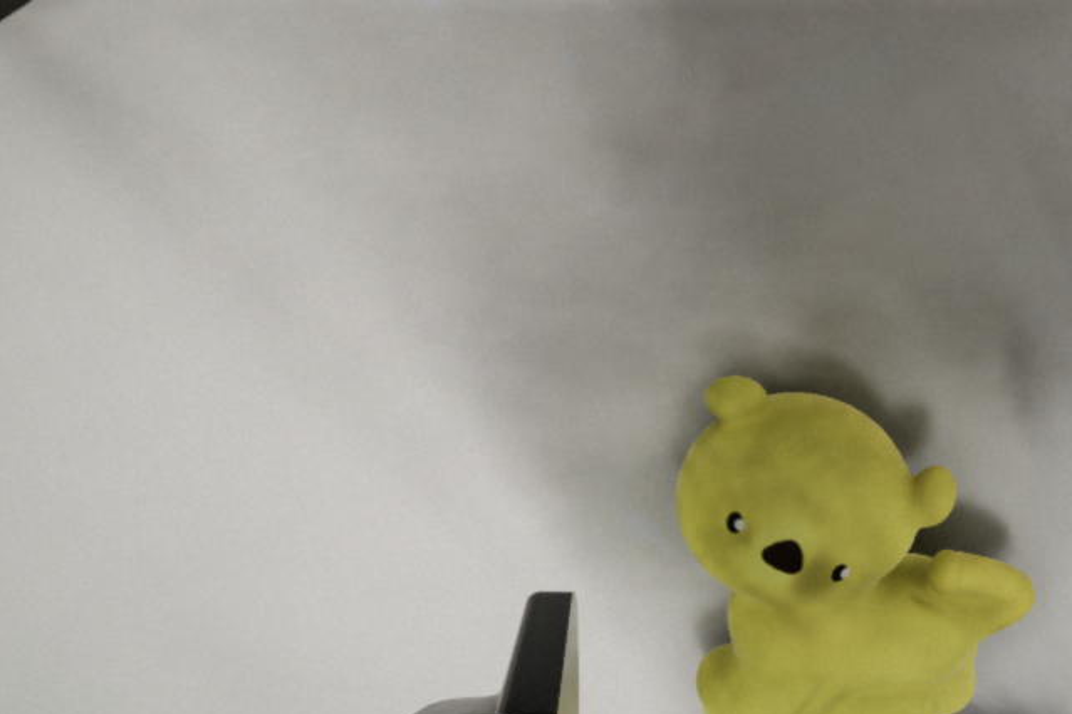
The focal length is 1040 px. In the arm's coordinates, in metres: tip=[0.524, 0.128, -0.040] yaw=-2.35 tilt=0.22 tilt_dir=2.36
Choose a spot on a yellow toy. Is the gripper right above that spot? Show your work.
Yellow toy: at (806, 525)
Going straight down, the gripper lands at: (817, 520)
Error right in the image ≈ -0.002 m
Error up in the image ≈ -0.001 m
Image right, in the arm's axes = (cos(yaw), sin(yaw)) = (cos(-2.35), sin(-2.35)) = (-0.703, -0.711)
Image up, in the arm's axes = (-sin(yaw), cos(yaw)) = (0.711, -0.703)
Move = error right × image right + error up × image up = -0.002 × (-0.703, -0.711) + (-0.001) × (0.711, -0.703) = (0.001, 0.002) m
Goal = tip + move = (0.524, 0.128) + (0.001, 0.002) = (0.525, 0.130) m
Length of the move = √(0.001² + 0.002²) = 0.002 m
Lined up (within 0.02 m)? 0.002 < 0.02, so yes
